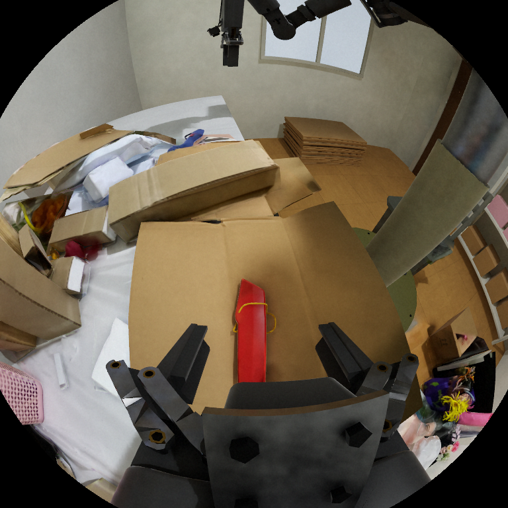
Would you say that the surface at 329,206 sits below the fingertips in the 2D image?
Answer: No.
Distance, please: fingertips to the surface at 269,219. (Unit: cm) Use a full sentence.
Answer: The gap from the gripper tips to the surface at 269,219 is around 16.8 cm.
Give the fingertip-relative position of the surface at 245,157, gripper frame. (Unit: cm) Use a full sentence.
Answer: In the end effector's own frame, reaching the surface at 245,157 takes a move of 2.0 cm to the left, 19.3 cm up and 18.6 cm forward.
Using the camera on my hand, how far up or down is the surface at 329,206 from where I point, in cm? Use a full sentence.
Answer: The vertical component of the surface at 329,206's offset from the gripper axis, in the wrist image, is 11.2 cm up.
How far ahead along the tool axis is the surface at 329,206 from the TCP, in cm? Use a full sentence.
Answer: The along-axis distance from the fingertips to the surface at 329,206 works out to 17.4 cm.
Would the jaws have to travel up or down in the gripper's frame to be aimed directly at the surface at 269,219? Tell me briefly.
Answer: It's up.
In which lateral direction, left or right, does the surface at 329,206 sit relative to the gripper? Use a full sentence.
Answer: Relative to the gripper, the surface at 329,206 is on the right.
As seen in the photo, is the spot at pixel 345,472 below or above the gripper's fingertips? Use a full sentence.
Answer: In the photo, the spot at pixel 345,472 is below the gripper's fingertips.
